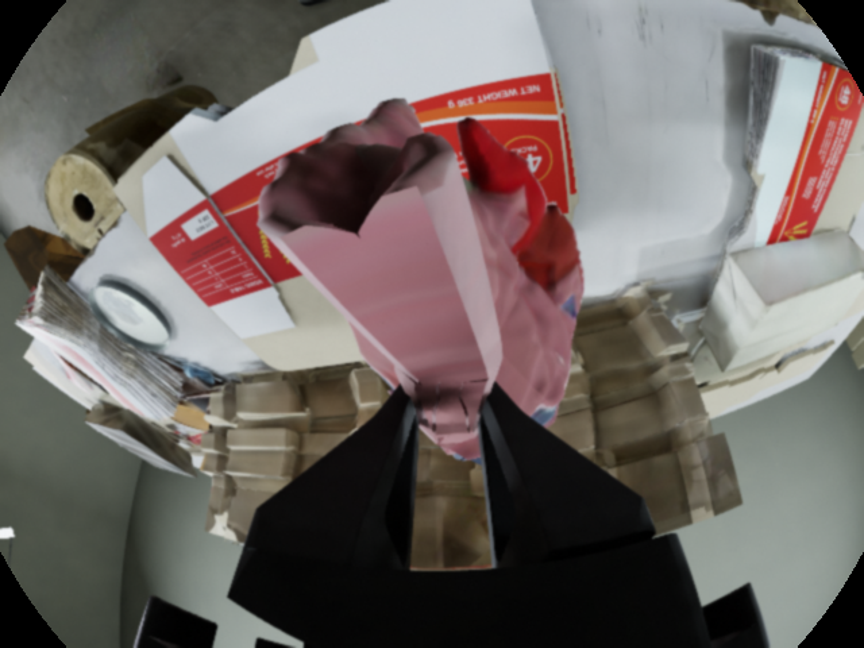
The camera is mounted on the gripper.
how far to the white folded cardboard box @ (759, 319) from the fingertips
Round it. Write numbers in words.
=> thirty-two centimetres
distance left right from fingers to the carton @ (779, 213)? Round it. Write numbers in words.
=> right: thirty-four centimetres
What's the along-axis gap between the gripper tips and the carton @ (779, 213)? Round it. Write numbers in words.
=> fourteen centimetres
